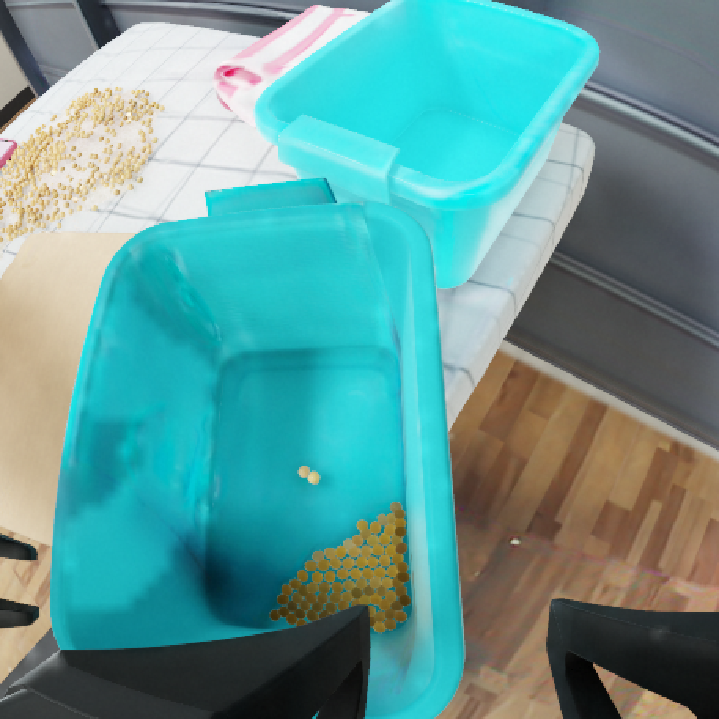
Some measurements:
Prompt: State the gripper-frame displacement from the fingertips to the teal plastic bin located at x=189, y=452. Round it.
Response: left: 13cm, up: 1cm, forward: 13cm

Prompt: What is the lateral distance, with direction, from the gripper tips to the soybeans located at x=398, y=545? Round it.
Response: left: 2cm

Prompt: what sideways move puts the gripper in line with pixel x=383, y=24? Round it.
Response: left: 3cm

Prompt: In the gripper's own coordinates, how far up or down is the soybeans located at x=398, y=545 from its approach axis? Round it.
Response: down: 3cm

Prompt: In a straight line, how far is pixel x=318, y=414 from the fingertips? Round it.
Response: 17cm

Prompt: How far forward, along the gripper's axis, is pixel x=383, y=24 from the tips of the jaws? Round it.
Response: 16cm

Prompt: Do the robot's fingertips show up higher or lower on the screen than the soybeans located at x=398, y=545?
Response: lower

